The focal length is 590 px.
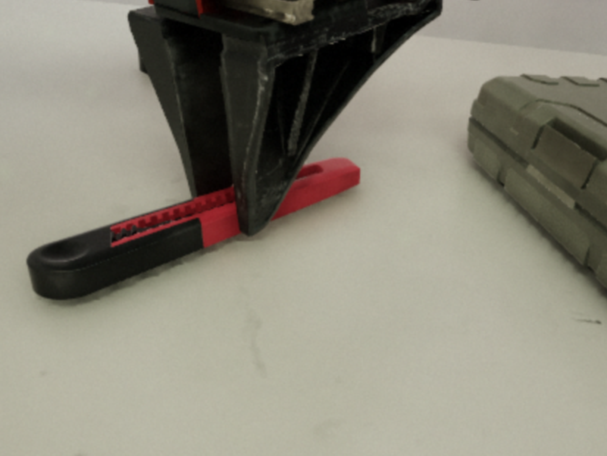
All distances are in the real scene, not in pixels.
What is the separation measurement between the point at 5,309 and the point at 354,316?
113 mm

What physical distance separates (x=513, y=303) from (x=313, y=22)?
0.400 ft

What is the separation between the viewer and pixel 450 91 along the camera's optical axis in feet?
1.527

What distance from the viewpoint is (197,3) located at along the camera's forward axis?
19.5cm

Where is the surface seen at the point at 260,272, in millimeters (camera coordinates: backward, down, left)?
(-223, 17, 16)

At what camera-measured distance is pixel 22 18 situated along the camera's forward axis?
57.0 centimetres

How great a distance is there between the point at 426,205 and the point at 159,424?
171 mm

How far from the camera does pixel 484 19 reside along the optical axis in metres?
0.674

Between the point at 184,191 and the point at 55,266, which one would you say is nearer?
the point at 55,266

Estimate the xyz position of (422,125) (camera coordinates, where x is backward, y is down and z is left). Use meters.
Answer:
(-0.387, -0.067, -0.079)

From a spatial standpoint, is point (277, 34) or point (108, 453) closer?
point (108, 453)

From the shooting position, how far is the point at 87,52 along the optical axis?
484 mm

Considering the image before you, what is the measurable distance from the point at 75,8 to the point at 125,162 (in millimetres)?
405

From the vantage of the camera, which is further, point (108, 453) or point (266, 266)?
point (266, 266)

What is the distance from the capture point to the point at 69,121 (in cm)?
34.8

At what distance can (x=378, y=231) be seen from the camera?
10.09 inches

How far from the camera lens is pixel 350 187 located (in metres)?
0.286

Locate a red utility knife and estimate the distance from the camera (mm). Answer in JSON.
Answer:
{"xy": [115, 241], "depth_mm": 208}
